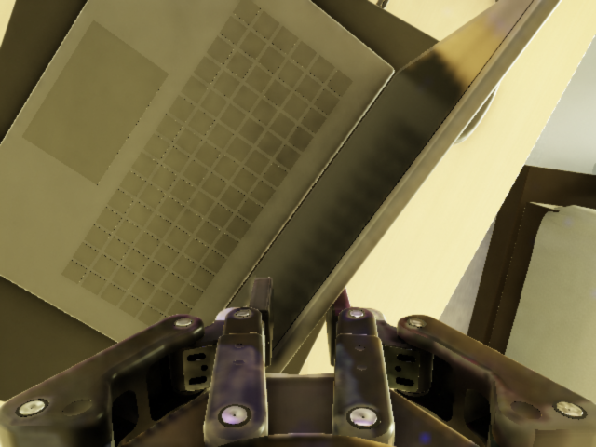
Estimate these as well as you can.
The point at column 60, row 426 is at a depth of 88 mm.
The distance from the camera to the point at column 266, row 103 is 358 mm.
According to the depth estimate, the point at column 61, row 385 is 102 mm from the camera.
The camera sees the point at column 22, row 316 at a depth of 396 mm.
